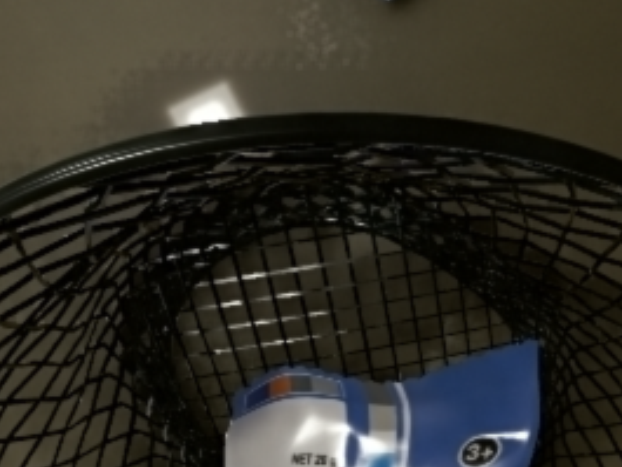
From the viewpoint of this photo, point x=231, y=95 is 16 centimeters away.
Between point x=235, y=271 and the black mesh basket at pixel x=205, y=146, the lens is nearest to the black mesh basket at pixel x=205, y=146.
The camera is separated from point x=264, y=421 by 13 centimeters.
